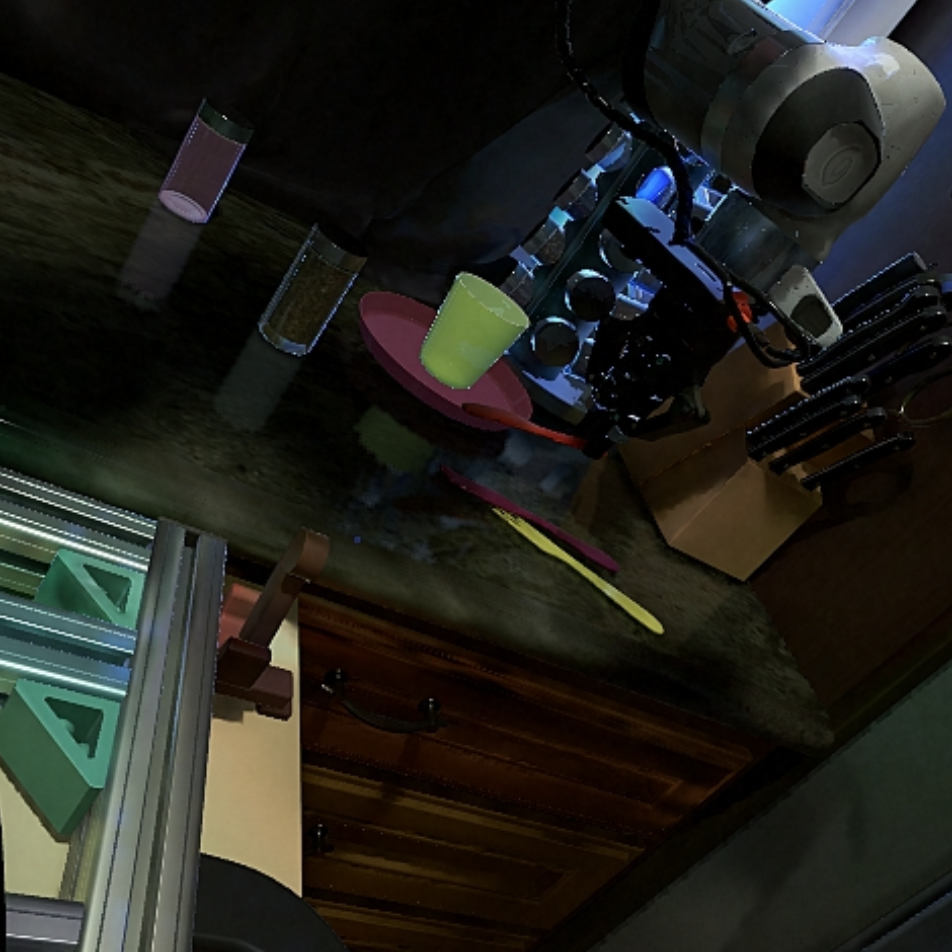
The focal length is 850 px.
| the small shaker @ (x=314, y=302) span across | 0.042 m |
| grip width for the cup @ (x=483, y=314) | 0.067 m |
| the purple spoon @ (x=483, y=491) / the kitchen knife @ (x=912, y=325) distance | 0.354 m |
